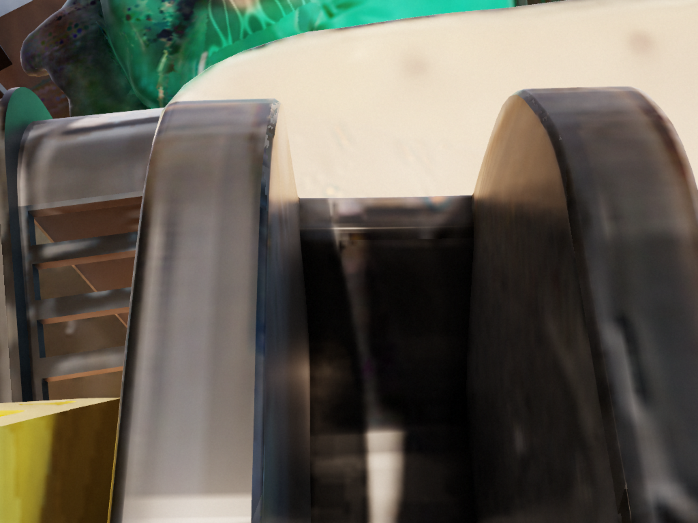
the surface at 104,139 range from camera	8 inches
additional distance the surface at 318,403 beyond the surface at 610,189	2 inches
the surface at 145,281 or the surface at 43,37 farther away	The surface at 43,37
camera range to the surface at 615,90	3 inches
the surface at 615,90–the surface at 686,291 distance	1 inch
